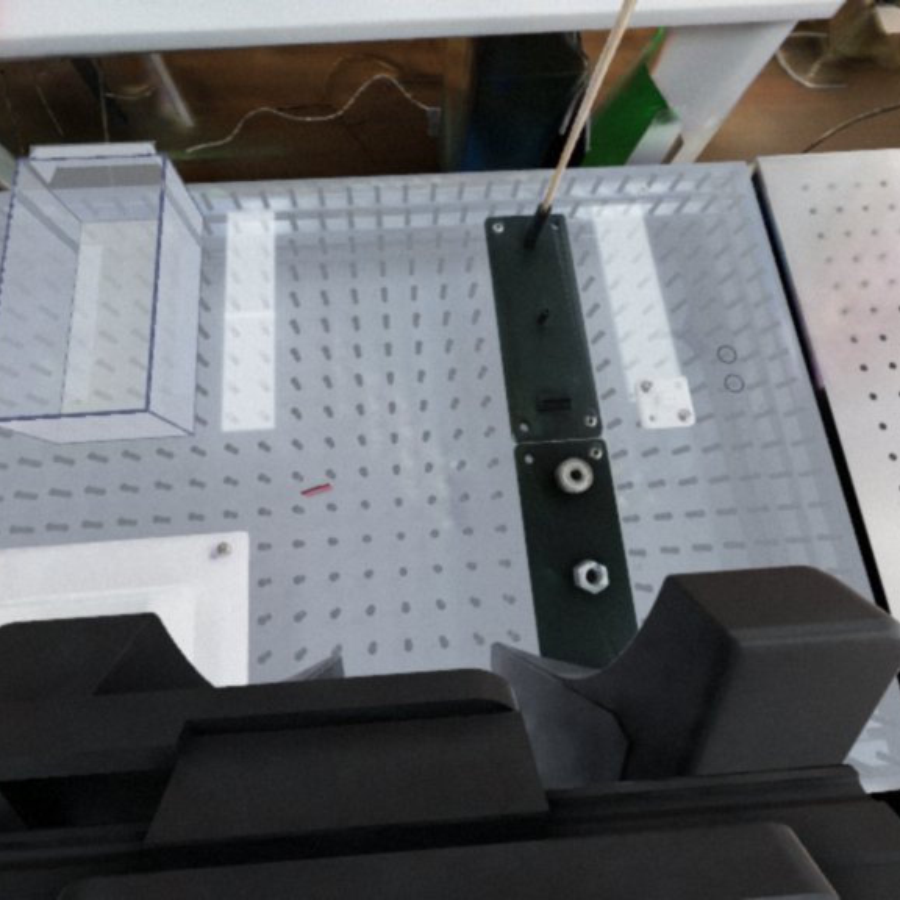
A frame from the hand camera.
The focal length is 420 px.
find the forward offset of the dark rectangular plate at [532, 363] from the fingertips along the gripper's axis
(in meters) Digits only. -> 0.222
What two moves in the plane perpendicular to the gripper's axis would put the TCP in line with the dark rectangular plate at [532, 363] (meters)? Digits only. Use signs: + is right and up. -> 0.103, 0.055
Is the thin wooden stick at [588, 103] leftward or rightward of the gripper? -> right
Could you tell me the side and height adjustment to line the gripper up with the small white square plate at [649, 397] (meters)? Digits only. Positive means right and up. -> 0.192, 0.032
How far forward until the jaws are level with the clear container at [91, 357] (meters)? Digits only. -> 0.233
